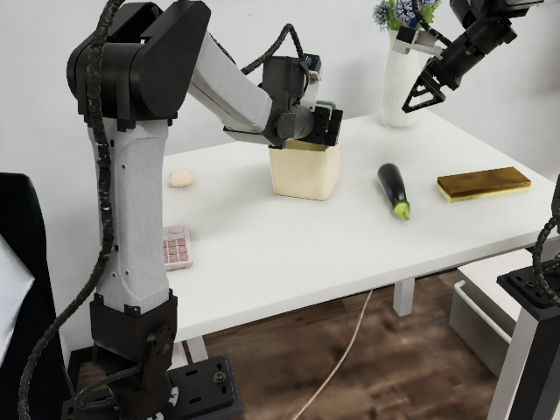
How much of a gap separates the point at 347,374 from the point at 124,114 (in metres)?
1.27

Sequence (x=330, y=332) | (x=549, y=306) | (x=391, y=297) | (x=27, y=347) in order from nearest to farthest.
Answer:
(x=549, y=306) < (x=27, y=347) < (x=330, y=332) < (x=391, y=297)

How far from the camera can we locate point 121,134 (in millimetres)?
398

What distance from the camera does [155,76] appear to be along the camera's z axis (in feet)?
1.26

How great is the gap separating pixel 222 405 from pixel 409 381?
1.04 metres

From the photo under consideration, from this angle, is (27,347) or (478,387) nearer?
(27,347)

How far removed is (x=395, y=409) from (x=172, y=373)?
3.220 feet

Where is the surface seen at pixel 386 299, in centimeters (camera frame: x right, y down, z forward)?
(40.7, 34.4, 169.7)

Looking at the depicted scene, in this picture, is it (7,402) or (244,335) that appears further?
(244,335)

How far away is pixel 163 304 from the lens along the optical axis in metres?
0.47

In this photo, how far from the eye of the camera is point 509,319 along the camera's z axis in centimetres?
124.8

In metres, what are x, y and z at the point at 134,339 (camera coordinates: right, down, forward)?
(-0.146, 0.130, 0.444)

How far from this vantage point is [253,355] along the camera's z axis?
153.5cm

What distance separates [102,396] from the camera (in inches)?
21.21

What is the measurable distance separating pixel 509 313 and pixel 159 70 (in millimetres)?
1218

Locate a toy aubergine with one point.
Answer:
(395,184)

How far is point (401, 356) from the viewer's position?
4.838 feet

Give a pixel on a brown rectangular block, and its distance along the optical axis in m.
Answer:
(511, 183), 0.834 m

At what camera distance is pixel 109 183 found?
41.3 cm
